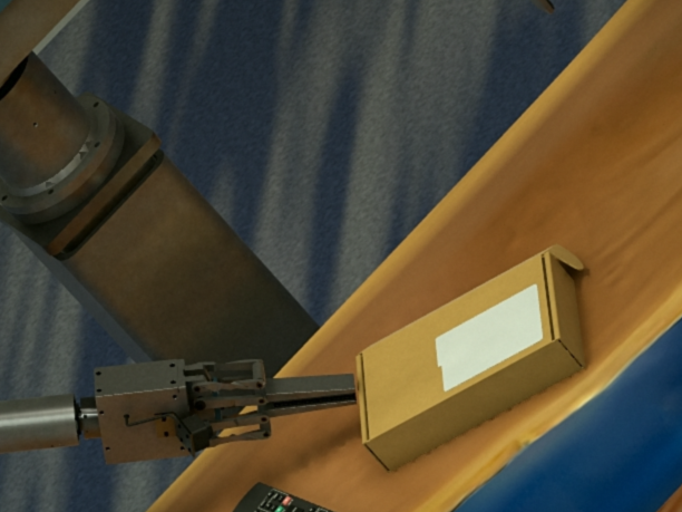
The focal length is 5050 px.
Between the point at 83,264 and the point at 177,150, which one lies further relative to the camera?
the point at 177,150

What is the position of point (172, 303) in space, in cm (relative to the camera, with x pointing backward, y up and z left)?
(-471.3, -4.5, 15.8)

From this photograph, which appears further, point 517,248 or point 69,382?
point 69,382

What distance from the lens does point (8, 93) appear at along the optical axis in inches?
180.53

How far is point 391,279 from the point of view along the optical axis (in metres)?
4.657

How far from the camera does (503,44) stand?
6116 mm

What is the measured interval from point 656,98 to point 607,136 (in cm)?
5.6

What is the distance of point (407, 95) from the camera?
616.4 centimetres

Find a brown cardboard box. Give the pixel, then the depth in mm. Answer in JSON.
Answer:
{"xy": [397, 384], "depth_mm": 4468}

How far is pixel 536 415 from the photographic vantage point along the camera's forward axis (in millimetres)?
4395

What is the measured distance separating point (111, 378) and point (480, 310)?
0.333 meters

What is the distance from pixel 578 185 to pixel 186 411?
42.0 cm

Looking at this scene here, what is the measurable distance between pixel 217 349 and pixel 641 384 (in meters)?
0.559

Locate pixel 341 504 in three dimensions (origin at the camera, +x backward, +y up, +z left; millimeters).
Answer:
(-4475, -220, 0)

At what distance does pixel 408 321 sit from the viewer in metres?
4.598

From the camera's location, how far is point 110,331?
4.807 metres

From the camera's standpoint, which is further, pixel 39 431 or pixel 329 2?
pixel 329 2

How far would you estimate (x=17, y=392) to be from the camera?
20.461ft
